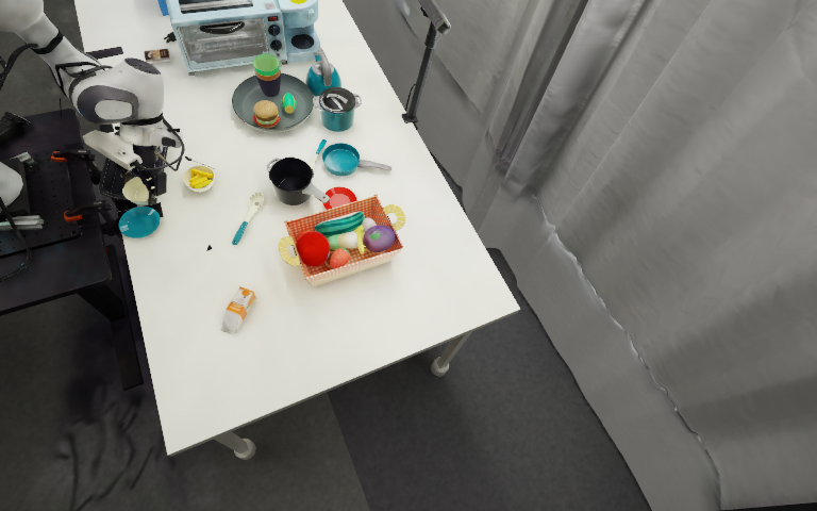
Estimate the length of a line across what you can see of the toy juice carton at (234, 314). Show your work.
Real size ≈ 11.7 cm
Edges: (224, 331), (249, 289)
Size in pixels = √((249 − 224)² + (331 − 289)²) = 49 px
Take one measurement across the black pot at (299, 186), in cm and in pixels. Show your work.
Real size ≈ 13.0 cm
Edges: (296, 158), (300, 204)
Size in pixels = √((300 − 296)² + (204 − 158)²) = 46 px
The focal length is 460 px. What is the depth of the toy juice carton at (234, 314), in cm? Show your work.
Depth = focal length × real size ÷ size in pixels = 460 × 11.7 ÷ 49 = 109.8 cm
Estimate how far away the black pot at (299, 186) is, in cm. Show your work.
Depth = focal length × real size ÷ size in pixels = 460 × 13.0 ÷ 46 = 130.0 cm
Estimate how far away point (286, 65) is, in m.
1.586
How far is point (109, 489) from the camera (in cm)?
158.5
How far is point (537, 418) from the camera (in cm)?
189.4
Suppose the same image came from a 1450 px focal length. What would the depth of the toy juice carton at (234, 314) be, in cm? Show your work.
Depth = focal length × real size ÷ size in pixels = 1450 × 11.7 ÷ 49 = 346.2 cm
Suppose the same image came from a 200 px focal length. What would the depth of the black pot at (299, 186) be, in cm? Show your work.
Depth = focal length × real size ÷ size in pixels = 200 × 13.0 ÷ 46 = 56.5 cm
